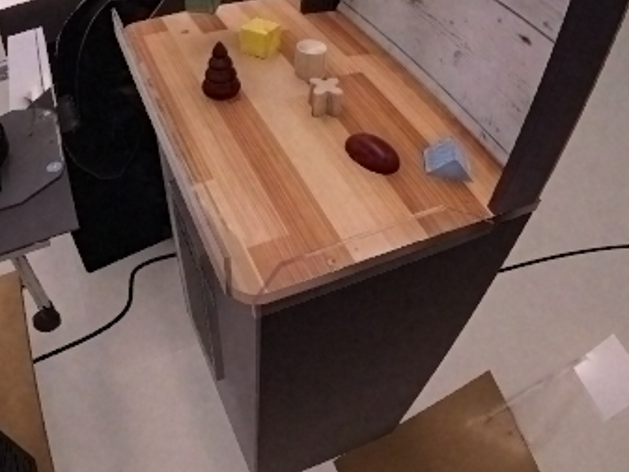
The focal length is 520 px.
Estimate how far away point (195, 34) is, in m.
0.51
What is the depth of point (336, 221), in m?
0.35
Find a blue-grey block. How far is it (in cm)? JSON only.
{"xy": [435, 163], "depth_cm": 37.5}
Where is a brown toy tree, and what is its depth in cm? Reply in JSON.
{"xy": [223, 86], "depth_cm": 41.9}
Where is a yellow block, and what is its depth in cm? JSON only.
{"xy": [267, 32], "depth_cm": 45.1}
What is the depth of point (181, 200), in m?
0.49
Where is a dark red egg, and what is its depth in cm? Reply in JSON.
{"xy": [377, 150], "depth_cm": 37.3}
